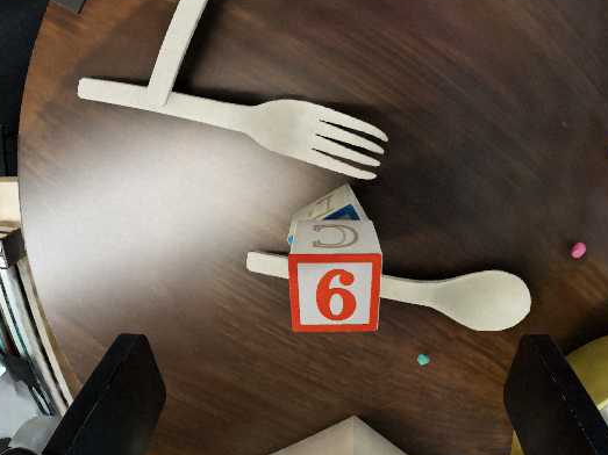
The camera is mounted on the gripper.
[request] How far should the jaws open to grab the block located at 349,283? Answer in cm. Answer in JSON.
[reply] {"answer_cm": 3}
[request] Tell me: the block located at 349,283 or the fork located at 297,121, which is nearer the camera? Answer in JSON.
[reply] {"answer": "block"}
